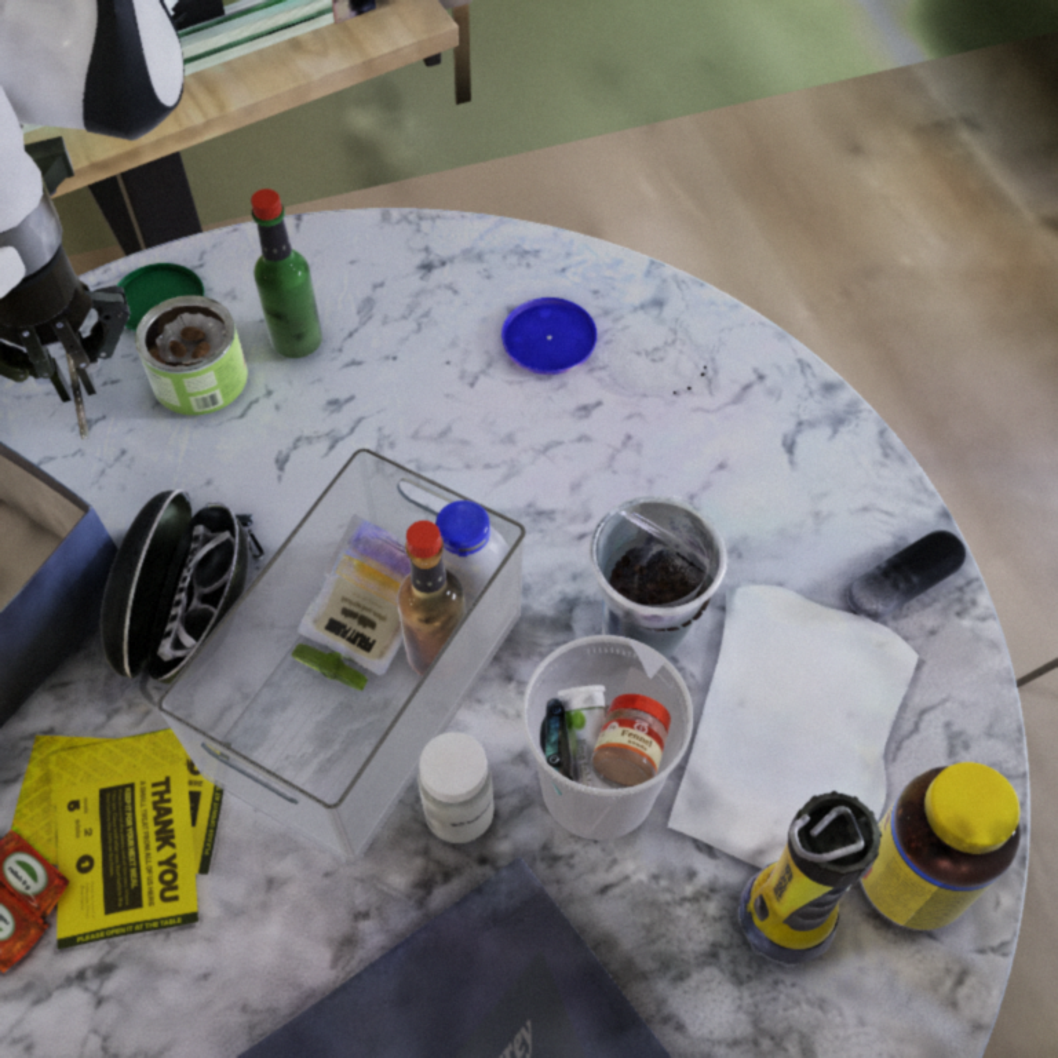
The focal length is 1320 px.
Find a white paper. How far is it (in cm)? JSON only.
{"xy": [763, 747], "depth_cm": 101.4}
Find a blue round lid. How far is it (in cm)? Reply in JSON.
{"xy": [566, 347], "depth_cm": 122.1}
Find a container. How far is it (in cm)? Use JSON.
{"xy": [646, 521], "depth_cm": 97.5}
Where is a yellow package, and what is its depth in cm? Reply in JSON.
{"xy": [132, 788], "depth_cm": 99.3}
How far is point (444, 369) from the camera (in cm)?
121.0
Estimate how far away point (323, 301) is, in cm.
125.3
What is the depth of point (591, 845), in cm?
97.5
